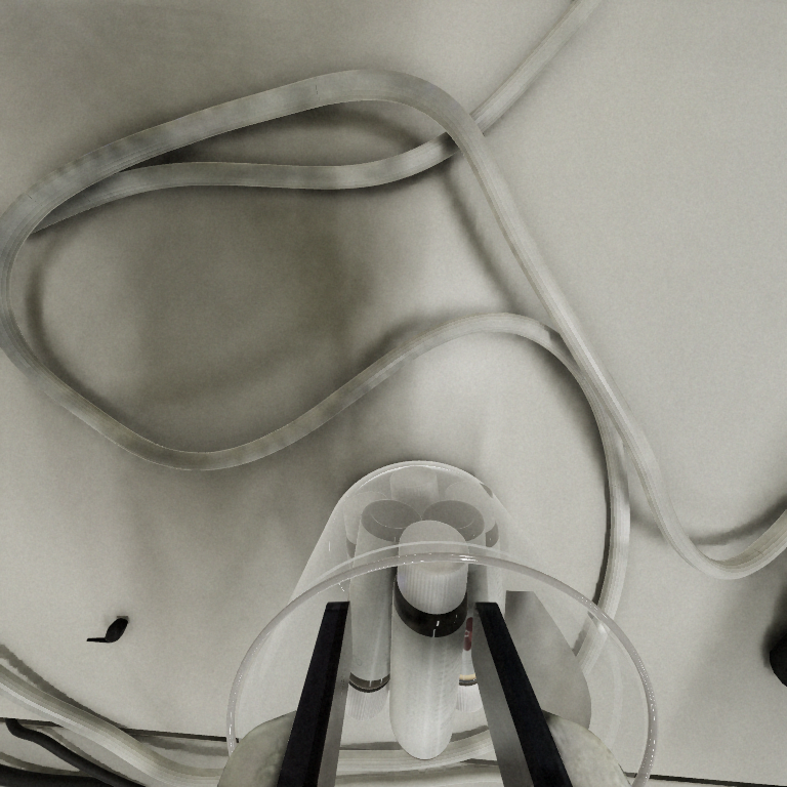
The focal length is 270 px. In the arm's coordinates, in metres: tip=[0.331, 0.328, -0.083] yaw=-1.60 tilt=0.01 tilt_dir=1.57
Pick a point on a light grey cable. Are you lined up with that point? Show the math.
Light grey cable: pixel (92, 169)
Spot straight below the gripper: (409, 587)
Gap right in the picture: about -0.125 m
Gap up in the picture: about 0.155 m
Picture right, in the arm's axes = (cos(yaw), sin(yaw)) = (cos(-1.60), sin(-1.60)) = (-0.029, -1.000)
Picture up, in the arm's axes = (-sin(yaw), cos(yaw)) = (1.000, -0.029)
Move = gap right * picture right + gap up * picture up = -0.125 * (-0.029, -1.000) + 0.155 * (1.000, -0.029) = (0.159, 0.121) m
Goal = tip + move = (0.331, 0.328) + (0.159, 0.121) = (0.490, 0.449) m
Distance to move = sqrt(0.159^2 + 0.121^2) = 0.200 m
Lined up (within 0.02 m)? 0.200 >= 0.02, so no
